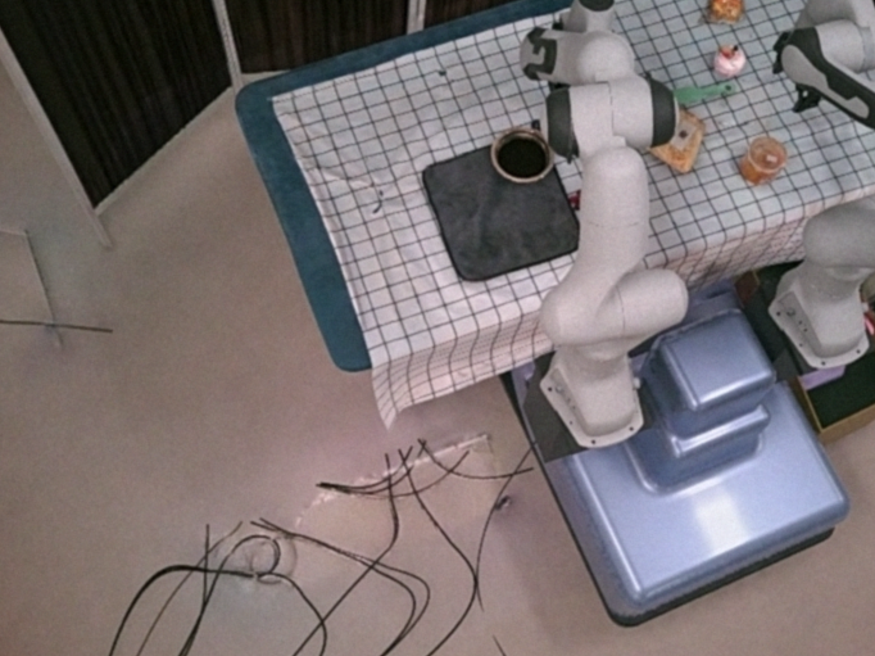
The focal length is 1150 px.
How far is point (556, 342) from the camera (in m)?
1.93
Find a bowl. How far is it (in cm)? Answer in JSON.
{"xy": [531, 155], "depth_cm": 243.8}
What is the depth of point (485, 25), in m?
2.58
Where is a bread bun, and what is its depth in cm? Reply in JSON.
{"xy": [730, 7], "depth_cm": 259.3}
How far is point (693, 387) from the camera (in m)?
2.26
